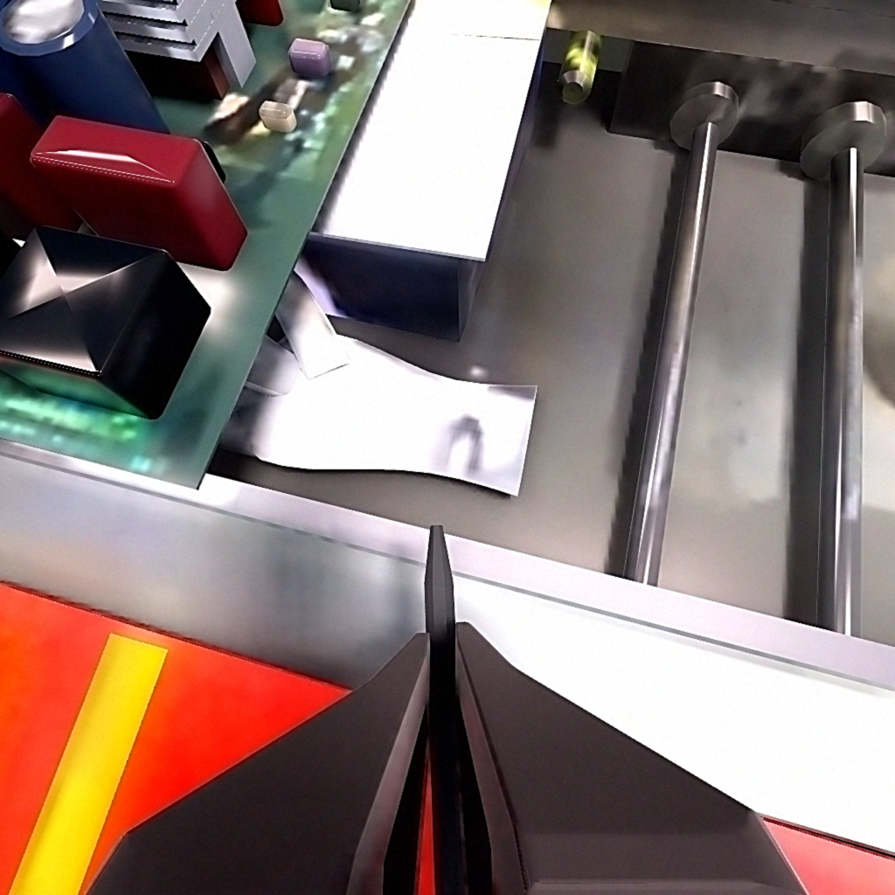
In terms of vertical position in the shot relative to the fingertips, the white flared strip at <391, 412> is further up.
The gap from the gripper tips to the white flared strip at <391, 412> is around 7 inches.
